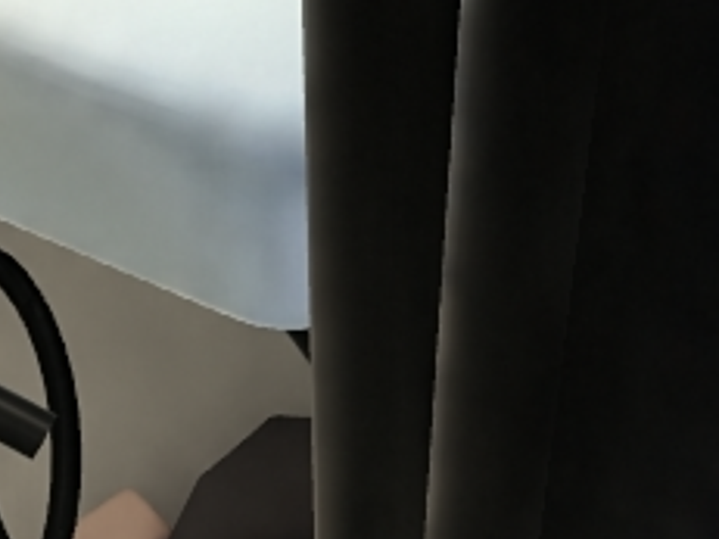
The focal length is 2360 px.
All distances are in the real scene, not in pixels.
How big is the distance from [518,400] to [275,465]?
87.5 centimetres

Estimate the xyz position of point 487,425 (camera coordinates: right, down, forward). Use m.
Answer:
(0.006, 0.007, 0.107)

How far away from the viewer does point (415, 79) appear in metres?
0.125

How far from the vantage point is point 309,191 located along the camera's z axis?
0.143 meters

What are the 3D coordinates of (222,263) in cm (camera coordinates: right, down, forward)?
(-1.4, -0.1, 23.7)

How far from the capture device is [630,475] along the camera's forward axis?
10.5cm

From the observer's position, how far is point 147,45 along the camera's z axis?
0.221 m

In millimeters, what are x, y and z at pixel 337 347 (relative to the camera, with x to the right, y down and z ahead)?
(-1, 5, 151)

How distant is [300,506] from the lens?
960 mm

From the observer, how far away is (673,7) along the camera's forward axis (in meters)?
0.086

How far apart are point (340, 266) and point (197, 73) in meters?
0.080

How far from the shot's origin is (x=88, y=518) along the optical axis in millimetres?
971

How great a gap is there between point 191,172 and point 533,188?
0.134 metres

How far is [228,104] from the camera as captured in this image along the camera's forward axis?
0.718 ft

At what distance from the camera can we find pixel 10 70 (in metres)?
0.227
